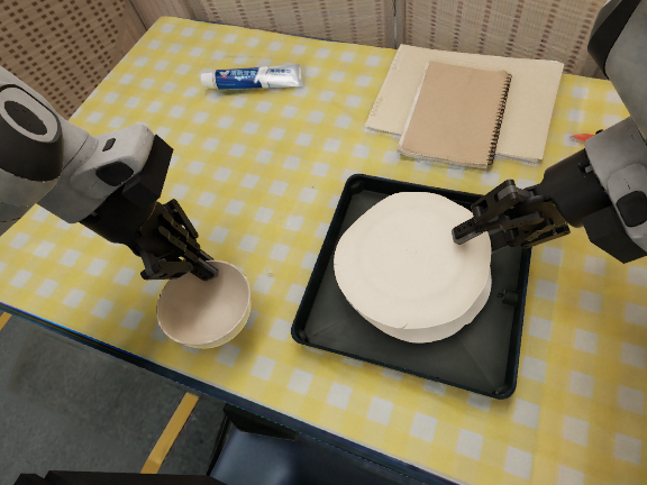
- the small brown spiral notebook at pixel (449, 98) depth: 0.733 m
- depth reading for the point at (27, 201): 0.354 m
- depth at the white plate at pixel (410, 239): 0.555 m
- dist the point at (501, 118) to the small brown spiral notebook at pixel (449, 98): 0.095 m
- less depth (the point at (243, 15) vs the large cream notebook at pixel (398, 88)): the large cream notebook at pixel (398, 88)
